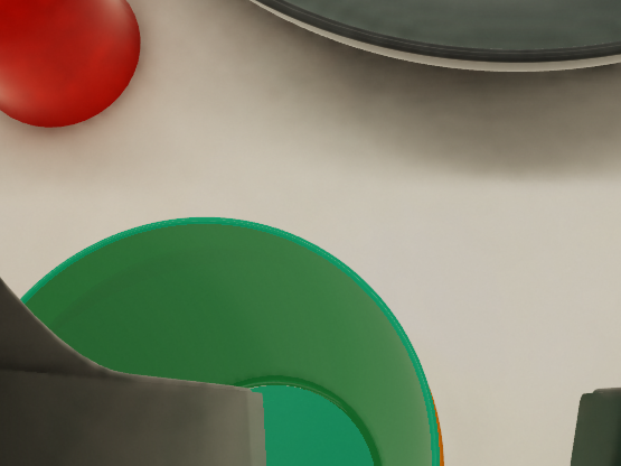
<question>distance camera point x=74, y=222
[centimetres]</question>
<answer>That's 29.1 centimetres.</answer>
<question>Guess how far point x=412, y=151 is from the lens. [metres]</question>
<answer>Maybe 0.284 metres.</answer>
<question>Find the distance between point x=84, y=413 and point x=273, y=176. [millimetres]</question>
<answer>That's roughly 241 millimetres.</answer>
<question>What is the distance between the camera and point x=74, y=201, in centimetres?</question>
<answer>Roughly 29.3 centimetres.</answer>
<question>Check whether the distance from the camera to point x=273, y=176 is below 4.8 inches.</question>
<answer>no</answer>
